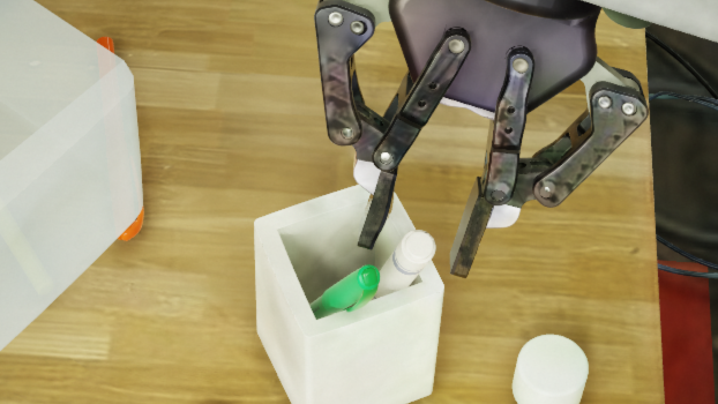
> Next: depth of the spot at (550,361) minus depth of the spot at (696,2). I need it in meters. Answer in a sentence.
The spot at (550,361) is 0.250 meters farther back.
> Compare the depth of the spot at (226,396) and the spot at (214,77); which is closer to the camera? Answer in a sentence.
The spot at (226,396) is closest.
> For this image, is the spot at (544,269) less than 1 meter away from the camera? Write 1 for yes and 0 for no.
1
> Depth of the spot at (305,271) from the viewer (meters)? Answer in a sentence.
It's roughly 0.759 meters from the lens.
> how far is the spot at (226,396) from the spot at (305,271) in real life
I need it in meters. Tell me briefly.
Close to 0.075 meters.
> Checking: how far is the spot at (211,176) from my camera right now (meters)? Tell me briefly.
Looks like 0.854 meters.
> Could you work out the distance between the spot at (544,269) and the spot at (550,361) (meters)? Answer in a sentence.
I'd say 0.075 meters.
